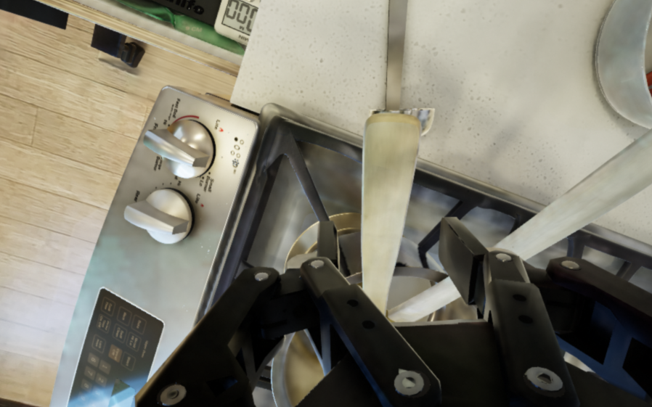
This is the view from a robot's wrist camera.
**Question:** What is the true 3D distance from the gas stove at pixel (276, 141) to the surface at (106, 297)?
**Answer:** Best guess: 0.261 meters.

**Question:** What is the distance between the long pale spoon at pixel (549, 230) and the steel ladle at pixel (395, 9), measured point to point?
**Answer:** ~0.243 meters

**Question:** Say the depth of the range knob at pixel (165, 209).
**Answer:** It's roughly 0.333 meters from the lens.

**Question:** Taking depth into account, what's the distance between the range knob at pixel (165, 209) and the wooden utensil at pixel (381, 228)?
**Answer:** 0.224 meters or so.

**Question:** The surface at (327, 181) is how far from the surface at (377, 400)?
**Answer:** Approximately 0.307 meters.

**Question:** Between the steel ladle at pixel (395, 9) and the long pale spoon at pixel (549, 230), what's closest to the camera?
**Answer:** The nearer one is the long pale spoon.

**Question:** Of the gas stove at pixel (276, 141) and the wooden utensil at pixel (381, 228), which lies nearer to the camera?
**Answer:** The closer one is the wooden utensil.

